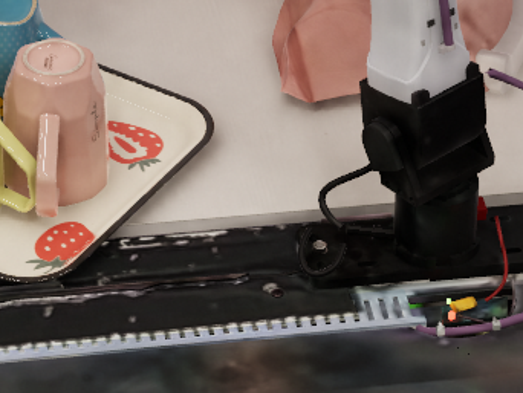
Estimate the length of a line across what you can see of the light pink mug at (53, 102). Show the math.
Physical size ≈ 13.0 cm
Opposite edges: (33, 42), (86, 200)
Size in pixels = √((86 − 33)² + (200 − 42)²) = 167 px
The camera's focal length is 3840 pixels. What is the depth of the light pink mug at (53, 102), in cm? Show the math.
Distance = focal length × physical size ÷ size in pixels = 3840 × 13.0 ÷ 167 = 298.9 cm
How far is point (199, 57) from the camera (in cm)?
312.4
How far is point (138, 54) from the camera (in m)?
3.128
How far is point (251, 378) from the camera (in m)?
2.798
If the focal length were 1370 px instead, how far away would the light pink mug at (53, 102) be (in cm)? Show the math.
Distance = focal length × physical size ÷ size in pixels = 1370 × 13.0 ÷ 167 = 106.6 cm
